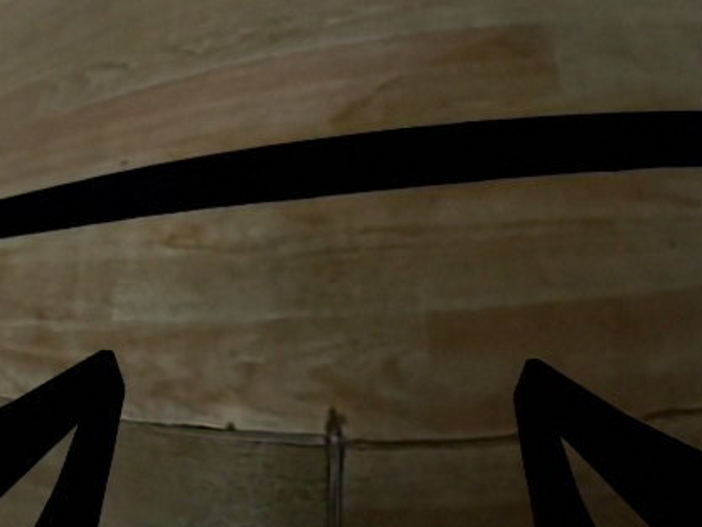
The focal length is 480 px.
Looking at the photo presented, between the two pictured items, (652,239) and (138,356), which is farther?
(138,356)

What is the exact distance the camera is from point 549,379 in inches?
3.75

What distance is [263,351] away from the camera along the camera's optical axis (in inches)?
9.81

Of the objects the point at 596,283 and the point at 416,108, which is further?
the point at 416,108

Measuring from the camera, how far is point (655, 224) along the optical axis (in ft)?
0.721

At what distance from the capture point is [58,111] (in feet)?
1.161

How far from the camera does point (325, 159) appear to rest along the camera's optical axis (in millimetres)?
274

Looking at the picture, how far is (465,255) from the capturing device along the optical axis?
0.787 ft

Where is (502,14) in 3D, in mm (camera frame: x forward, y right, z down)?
(279, 103, -166)

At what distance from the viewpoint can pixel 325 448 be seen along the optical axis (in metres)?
0.227

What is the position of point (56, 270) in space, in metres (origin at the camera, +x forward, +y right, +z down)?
(0.300, -0.214, 0.007)

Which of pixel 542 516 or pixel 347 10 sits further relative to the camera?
pixel 347 10

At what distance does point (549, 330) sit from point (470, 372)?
0.044 meters

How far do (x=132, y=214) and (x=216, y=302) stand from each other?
95 millimetres

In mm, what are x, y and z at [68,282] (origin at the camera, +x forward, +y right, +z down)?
(294, -199, 15)

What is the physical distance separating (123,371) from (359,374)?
14.7 cm

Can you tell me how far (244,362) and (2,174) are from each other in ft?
1.027

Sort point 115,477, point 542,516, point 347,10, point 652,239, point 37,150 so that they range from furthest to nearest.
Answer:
point 37,150 > point 347,10 > point 115,477 > point 652,239 > point 542,516

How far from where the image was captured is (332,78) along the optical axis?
291 millimetres

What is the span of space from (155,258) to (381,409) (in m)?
0.166

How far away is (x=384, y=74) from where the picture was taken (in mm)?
283

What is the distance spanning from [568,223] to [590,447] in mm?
178

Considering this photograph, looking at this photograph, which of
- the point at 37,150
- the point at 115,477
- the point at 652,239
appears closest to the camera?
the point at 652,239
